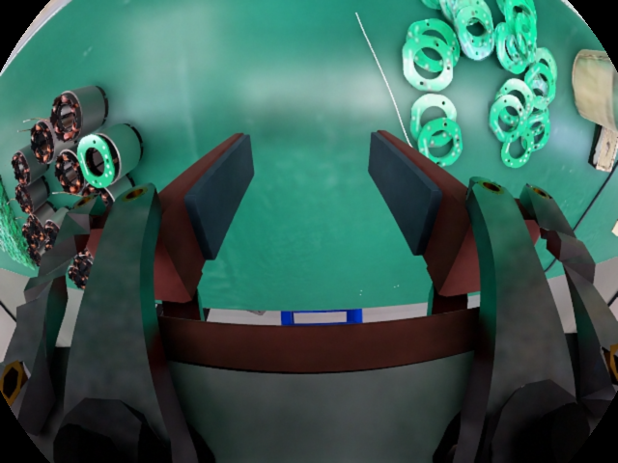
- camera-to-silver copper-wound stator near x=119, y=148 distance: 130 millimetres.
- measured depth of the green ring circuit board near x=504, y=149: 157 millimetres.
- the silver copper-wound stator near x=119, y=148 / the green ring circuit board near x=504, y=149 distance: 318 millimetres.
